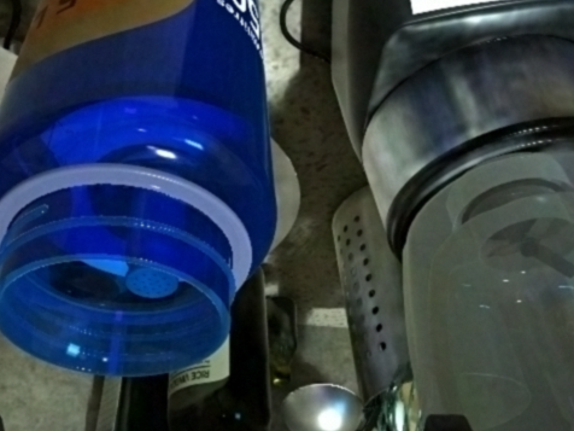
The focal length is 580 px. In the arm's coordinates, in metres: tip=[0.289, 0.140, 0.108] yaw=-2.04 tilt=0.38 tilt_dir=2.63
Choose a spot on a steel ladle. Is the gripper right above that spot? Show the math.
Steel ladle: at (311, 417)
Where the gripper would land: (214, 302)
Gap right in the picture ≈ 0.071 m
Gap up in the picture ≈ -0.286 m
Picture right, in the arm's axes = (cos(yaw), sin(yaw)) = (cos(-2.04), sin(-2.04)) = (-0.452, -0.892)
Picture up, in the arm's axes = (-sin(yaw), cos(yaw)) = (0.892, -0.452)
Move = gap right · picture right + gap up · picture up = 0.071 · (-0.452, -0.892) + (-0.286) · (0.892, -0.452) = (-0.287, 0.066) m
Target = tip + move = (0.289, 0.140) + (-0.287, 0.066) = (0.002, 0.206) m
Length of the move = √((-0.287)² + 0.066²) = 0.294 m
Lined up (within 0.02 m)? 0.294 ≥ 0.02, so no
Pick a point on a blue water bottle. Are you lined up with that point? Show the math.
Blue water bottle: at (169, 199)
Where the gripper would land: (214, 302)
Gap right in the picture ≈ -0.012 m
Gap up in the picture ≈ 0.015 m
Picture right, in the arm's axes = (cos(yaw), sin(yaw)) = (cos(-2.04), sin(-2.04)) = (-0.452, -0.892)
Picture up, in the arm's axes = (-sin(yaw), cos(yaw)) = (0.892, -0.452)
Move = gap right · picture right + gap up · picture up = -0.012 · (-0.452, -0.892) + 0.015 · (0.892, -0.452) = (0.019, 0.004) m
Target = tip + move = (0.289, 0.140) + (0.019, 0.004) = (0.308, 0.144) m
Length of the move = √(0.019² + 0.004²) = 0.019 m
Lined up (within 0.02 m)? 0.019 < 0.02, so yes
